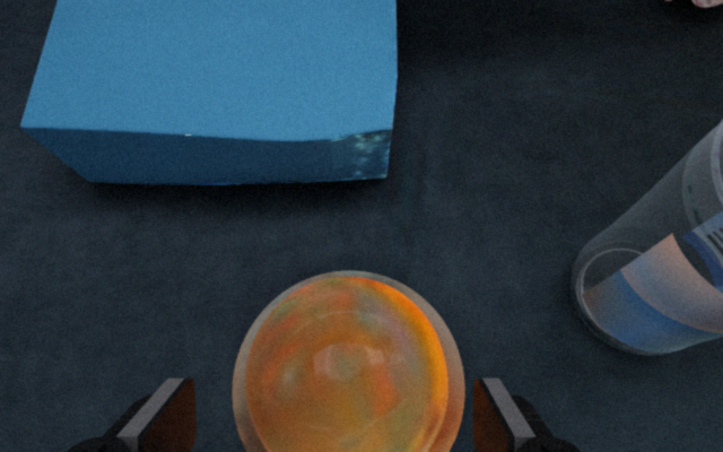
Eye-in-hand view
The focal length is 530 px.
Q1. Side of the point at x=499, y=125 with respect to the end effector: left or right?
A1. right

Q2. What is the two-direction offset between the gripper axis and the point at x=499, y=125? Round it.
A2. right 7 cm; up 9 cm

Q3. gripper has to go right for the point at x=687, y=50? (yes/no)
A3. yes

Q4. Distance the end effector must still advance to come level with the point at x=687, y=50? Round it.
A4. 11 cm

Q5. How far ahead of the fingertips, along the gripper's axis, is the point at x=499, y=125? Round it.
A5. 9 cm

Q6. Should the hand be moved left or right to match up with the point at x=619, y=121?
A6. right

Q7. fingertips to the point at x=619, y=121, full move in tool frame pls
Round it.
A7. right 13 cm; up 9 cm; forward 9 cm

